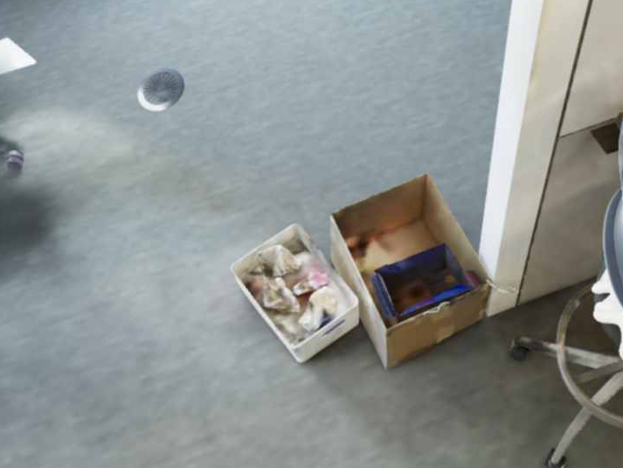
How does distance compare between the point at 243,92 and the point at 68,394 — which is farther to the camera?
the point at 243,92

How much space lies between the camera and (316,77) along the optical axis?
3168 millimetres

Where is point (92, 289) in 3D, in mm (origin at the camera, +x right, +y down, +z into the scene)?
(-773, 194, 2771)

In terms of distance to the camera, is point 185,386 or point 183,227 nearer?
point 185,386

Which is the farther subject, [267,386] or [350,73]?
[350,73]

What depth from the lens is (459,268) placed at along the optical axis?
235.3 cm

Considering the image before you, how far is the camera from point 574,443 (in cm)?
228.1

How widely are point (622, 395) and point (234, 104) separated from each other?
1830mm

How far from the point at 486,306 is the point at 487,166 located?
603 mm

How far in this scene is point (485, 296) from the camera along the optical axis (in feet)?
7.790

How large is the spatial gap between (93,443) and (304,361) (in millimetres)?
706

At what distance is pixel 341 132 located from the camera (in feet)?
9.851

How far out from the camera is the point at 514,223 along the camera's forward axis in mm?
2043

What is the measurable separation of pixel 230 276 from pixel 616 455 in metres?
1.383

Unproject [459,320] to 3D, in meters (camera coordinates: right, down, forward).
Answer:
(0.472, 0.276, 2.429)

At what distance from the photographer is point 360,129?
9.844ft

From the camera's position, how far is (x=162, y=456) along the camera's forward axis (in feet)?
7.961
